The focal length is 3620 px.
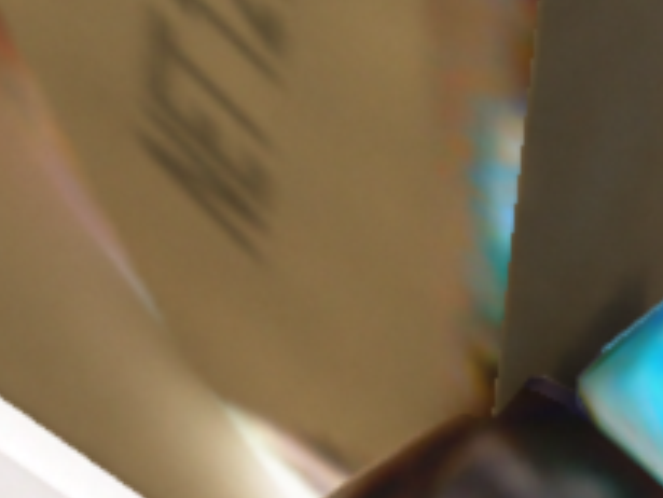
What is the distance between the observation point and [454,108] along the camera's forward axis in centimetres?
69.4

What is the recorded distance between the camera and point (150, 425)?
87.3 centimetres

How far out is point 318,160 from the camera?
0.740m

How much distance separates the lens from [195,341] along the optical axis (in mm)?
829

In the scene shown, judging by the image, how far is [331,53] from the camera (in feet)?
2.328

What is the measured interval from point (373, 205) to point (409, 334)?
0.038m

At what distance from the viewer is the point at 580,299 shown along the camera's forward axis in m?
0.769

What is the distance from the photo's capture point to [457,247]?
0.727 meters

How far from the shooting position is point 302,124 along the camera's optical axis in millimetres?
735

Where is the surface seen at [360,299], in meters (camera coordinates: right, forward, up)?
(0.006, 0.767, -0.011)

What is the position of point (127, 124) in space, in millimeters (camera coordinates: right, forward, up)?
(-44, 782, 27)

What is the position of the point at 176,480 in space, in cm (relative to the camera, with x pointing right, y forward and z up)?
(-3.8, 88.4, -5.6)

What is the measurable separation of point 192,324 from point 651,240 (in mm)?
109

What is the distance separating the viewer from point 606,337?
80.0 centimetres
